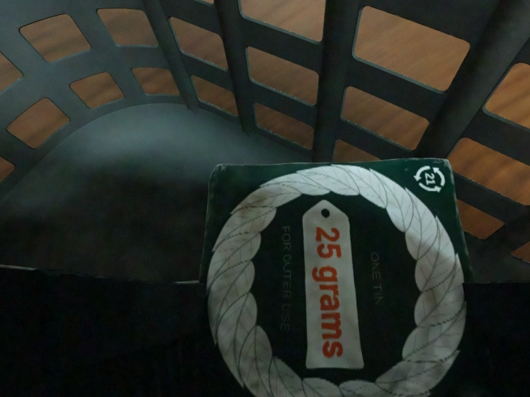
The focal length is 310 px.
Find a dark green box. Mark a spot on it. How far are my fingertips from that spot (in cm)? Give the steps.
Where the fingertips would meet: pixel (322, 303), depth ≈ 8.6 cm
Dark green box: pixel (371, 301), depth ≈ 6.7 cm
Ahead = object depth − fingertip depth = 6.7 − 8.6 = -1.9 cm
Right of the fingertips ≈ 0.9 cm
Down from the fingertips ≈ -0.5 cm
Total distance = √(ahead² + right² + down²) = √((-1.9)² + 0.9² + (-0.5)²) = 2.2 cm
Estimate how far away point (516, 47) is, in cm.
6.2
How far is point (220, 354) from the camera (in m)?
0.06
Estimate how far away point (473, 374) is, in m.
0.06
